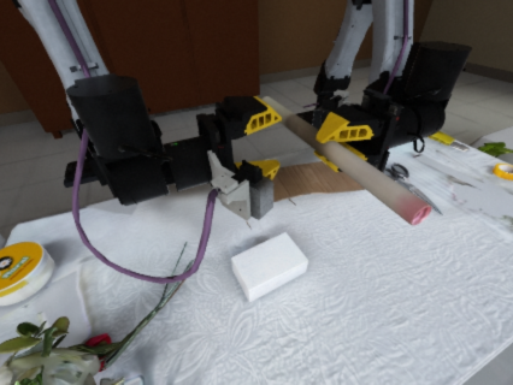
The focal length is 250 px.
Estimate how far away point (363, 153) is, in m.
0.328
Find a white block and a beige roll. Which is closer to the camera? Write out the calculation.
White block: at (270, 264), depth ≈ 35.7 cm
Beige roll: at (400, 202), depth ≈ 22.5 cm
Comparison: 22.5 < 35.7
Closer to the camera: beige roll
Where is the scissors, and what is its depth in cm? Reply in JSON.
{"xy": [407, 181], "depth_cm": 54.5}
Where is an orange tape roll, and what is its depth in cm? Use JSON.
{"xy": [502, 166], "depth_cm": 57.2}
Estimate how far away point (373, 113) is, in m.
0.318
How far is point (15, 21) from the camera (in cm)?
124.2
